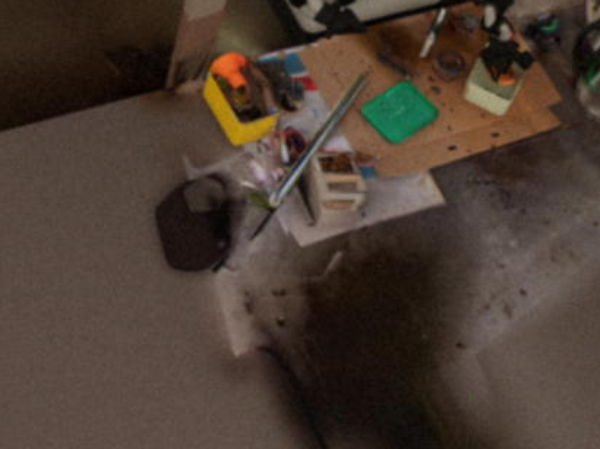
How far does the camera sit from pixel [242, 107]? 337 centimeters
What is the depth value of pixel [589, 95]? 369 centimeters
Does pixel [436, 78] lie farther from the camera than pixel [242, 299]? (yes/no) yes
